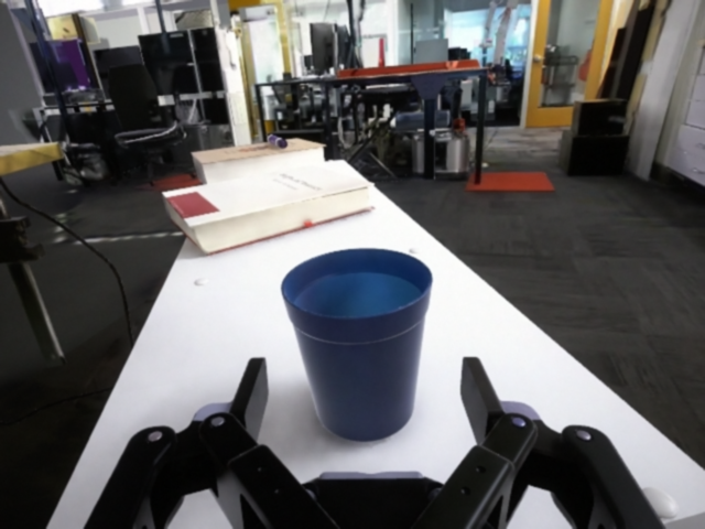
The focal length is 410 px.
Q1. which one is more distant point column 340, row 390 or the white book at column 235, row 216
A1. white book at column 235, row 216

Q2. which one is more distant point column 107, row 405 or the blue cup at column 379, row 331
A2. point column 107, row 405

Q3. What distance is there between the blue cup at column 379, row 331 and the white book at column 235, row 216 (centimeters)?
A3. 33.6

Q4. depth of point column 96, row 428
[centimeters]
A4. 23.7

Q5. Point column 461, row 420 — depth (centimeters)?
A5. 22.4

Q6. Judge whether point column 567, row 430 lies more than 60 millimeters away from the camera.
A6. yes

